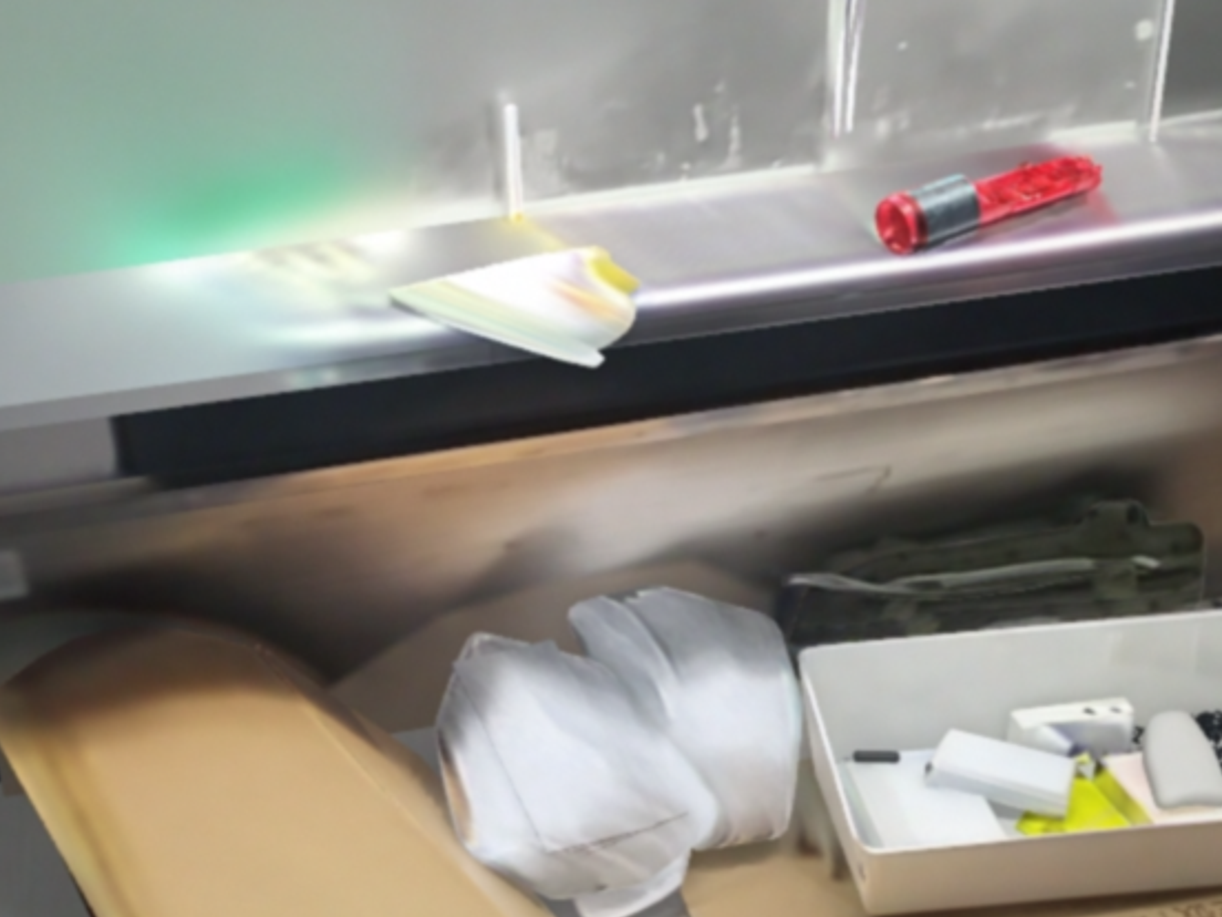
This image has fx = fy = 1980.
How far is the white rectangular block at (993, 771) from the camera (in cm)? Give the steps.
Physical span ≈ 9.8 cm
Opposite edges: (932, 756), (1071, 790)
Span in pixels = sqrt((1071 - 932)^2 + (790 - 756)^2) = 143 px
Depth = focal length * physical span / span in pixels = 1980 * 9.8 / 143 = 135.7 cm
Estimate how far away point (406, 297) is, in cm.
123.3
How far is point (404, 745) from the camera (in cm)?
150.5
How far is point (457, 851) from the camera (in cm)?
129.0
